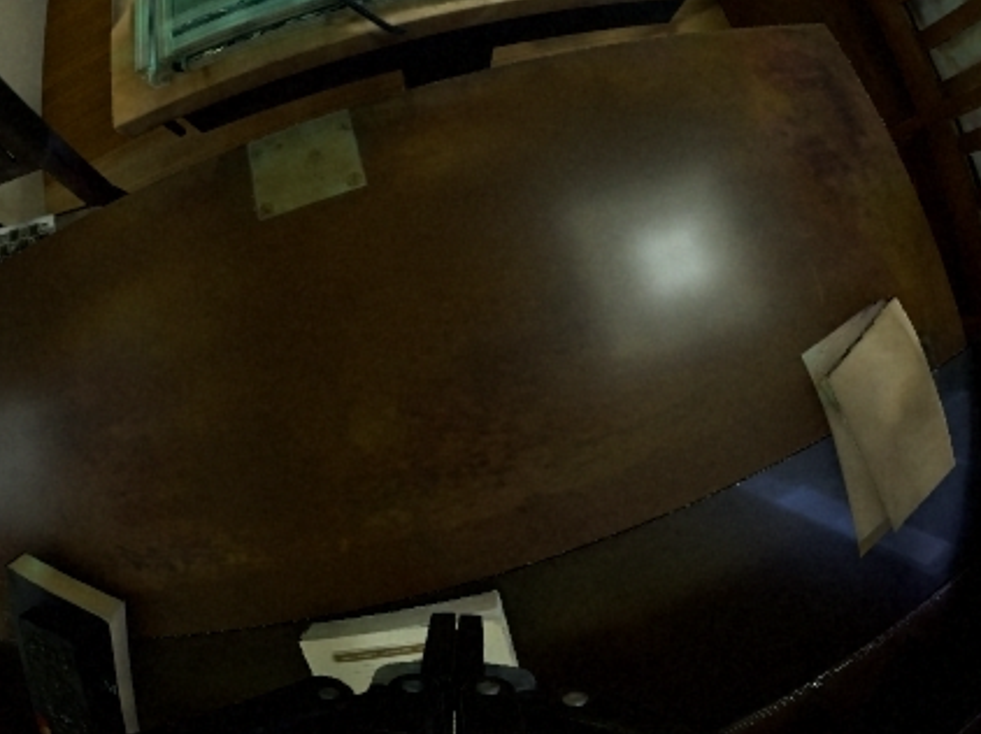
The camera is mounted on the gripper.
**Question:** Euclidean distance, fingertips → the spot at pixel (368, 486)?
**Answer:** 17.8 cm

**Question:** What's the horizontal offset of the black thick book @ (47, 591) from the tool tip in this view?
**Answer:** left: 30.1 cm

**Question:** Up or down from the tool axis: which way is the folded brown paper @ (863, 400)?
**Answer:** up

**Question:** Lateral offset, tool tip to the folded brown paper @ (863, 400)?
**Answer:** right: 28.5 cm

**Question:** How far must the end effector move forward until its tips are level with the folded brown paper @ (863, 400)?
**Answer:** 16.1 cm

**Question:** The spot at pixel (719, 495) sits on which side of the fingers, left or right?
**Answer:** right

